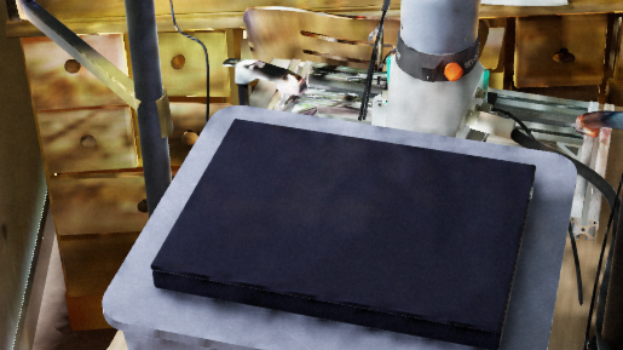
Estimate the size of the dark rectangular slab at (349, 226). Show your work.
Physical size ≈ 36.1 cm
Endpoints: (188, 197), (518, 258)
Apparent size = √((518 - 188)² + (258 - 197)²) = 336 px
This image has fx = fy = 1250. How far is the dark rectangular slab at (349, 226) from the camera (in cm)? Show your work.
Depth = focal length · physical size / apparent size = 1250 · 36.1 / 336 = 134.3 cm
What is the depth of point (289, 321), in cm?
124.9
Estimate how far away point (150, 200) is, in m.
1.629
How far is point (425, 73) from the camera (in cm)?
172.8
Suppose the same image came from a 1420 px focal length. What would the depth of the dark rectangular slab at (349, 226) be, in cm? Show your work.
Depth = focal length · physical size / apparent size = 1420 · 36.1 / 336 = 152.6 cm
